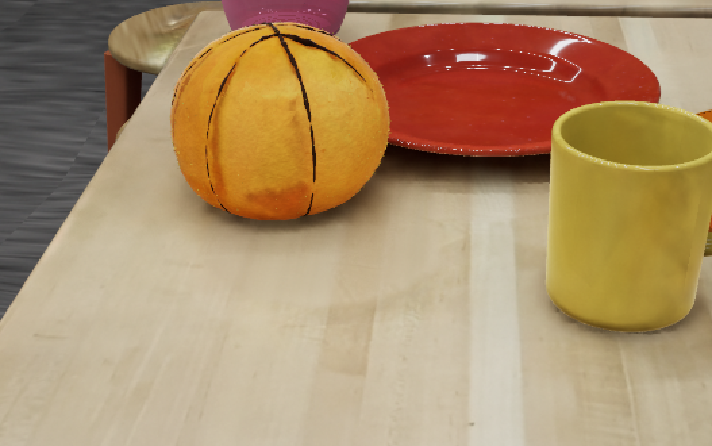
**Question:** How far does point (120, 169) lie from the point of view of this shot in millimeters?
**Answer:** 829mm.

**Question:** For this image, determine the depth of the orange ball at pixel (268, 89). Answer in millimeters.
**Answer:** 712mm.

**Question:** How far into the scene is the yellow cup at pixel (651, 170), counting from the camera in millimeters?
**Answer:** 592mm.

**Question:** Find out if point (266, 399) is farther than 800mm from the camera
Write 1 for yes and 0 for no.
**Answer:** 0

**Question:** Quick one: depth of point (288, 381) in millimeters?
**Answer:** 607mm.

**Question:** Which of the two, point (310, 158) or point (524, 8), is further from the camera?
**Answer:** Point (524, 8).

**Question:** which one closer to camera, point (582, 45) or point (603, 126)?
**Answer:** Point (603, 126).

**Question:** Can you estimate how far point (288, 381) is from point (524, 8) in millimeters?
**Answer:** 633mm.

